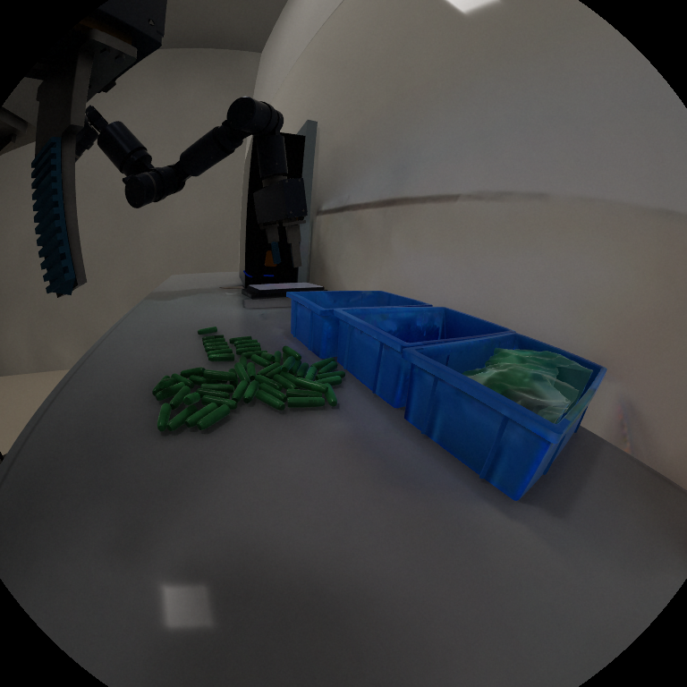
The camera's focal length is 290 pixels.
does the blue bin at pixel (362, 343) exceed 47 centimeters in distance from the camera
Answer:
no
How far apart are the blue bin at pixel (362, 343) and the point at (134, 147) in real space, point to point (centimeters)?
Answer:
around 67.5 centimeters
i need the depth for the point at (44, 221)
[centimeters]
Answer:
around 4.5 centimeters
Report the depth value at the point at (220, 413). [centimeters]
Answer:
around 15.6 centimeters
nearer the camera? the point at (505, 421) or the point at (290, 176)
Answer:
the point at (505, 421)
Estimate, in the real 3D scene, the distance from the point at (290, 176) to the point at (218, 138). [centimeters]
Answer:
around 21.8 centimeters
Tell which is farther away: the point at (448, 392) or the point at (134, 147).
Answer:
the point at (134, 147)
